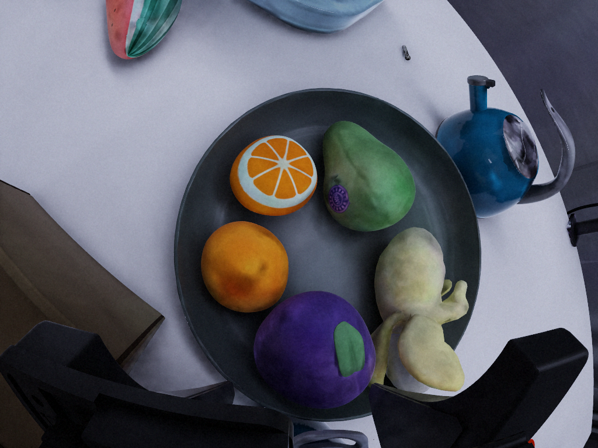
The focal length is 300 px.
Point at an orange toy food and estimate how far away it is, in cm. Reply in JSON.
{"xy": [240, 255], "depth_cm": 15.9}
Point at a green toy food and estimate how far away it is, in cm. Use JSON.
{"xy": [359, 160], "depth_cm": 18.5}
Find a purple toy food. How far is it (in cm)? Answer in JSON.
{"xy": [330, 370], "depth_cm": 14.5}
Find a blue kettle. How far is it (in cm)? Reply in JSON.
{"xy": [477, 126], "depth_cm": 23.4}
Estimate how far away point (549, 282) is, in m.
0.327
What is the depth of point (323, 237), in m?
0.224
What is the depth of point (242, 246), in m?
0.161
